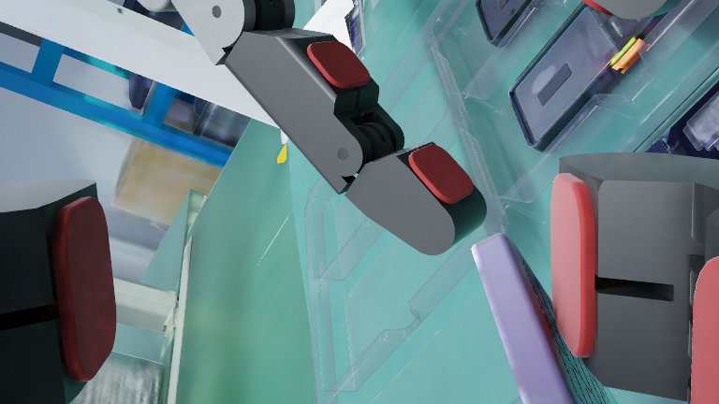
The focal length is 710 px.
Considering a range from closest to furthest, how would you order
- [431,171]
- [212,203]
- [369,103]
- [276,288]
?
[431,171], [369,103], [276,288], [212,203]

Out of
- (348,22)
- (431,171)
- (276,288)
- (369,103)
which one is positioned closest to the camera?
(431,171)

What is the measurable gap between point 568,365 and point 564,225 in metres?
0.03

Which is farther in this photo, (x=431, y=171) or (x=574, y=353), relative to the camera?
(x=431, y=171)

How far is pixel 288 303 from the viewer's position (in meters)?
0.61

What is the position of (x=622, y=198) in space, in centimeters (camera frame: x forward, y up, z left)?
(12.2, 0.1, -4.5)

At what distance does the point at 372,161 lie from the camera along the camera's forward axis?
1.077ft

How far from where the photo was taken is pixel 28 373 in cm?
12.6

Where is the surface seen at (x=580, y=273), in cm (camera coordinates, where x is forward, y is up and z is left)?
(12.9, -1.3, -4.0)

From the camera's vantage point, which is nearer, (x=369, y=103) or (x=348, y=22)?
(x=369, y=103)

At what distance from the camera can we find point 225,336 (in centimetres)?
73.9

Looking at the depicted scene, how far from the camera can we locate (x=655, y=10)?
0.25 m

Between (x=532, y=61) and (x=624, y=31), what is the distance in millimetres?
61

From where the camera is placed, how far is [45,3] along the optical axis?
2.170 ft

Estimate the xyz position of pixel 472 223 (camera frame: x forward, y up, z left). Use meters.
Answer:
(0.326, -0.010, -0.052)

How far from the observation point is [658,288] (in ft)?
0.41

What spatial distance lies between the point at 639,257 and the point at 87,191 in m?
0.11

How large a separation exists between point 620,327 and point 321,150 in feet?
0.73

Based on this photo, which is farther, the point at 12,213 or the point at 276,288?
the point at 276,288

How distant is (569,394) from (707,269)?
6.5 cm

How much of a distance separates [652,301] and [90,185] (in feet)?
0.38

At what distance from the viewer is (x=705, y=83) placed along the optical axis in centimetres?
26.6

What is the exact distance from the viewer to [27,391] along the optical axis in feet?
0.41
